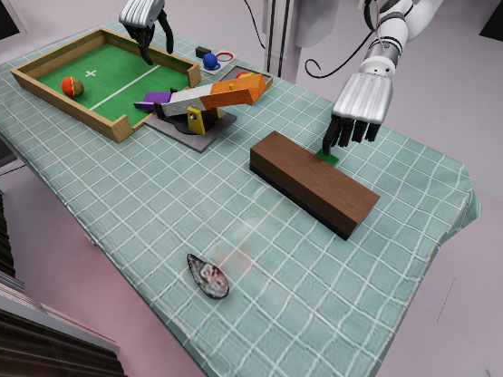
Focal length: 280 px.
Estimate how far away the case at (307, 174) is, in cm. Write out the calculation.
Actual size ≈ 23.5 cm
Edge pixels: (261, 139), (366, 218)
Apparent size = √((366 - 261)² + (218 - 139)²) = 131 px
Depth = focal length · actual size / apparent size = 280 · 23.5 / 131 = 50.2 cm
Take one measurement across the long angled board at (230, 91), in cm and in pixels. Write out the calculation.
Actual size ≈ 12.0 cm
Edge pixels: (205, 97), (265, 85)
Apparent size = √((265 - 205)² + (97 - 85)²) = 61 px
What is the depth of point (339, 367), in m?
0.379
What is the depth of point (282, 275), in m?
0.455
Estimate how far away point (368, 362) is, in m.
0.382
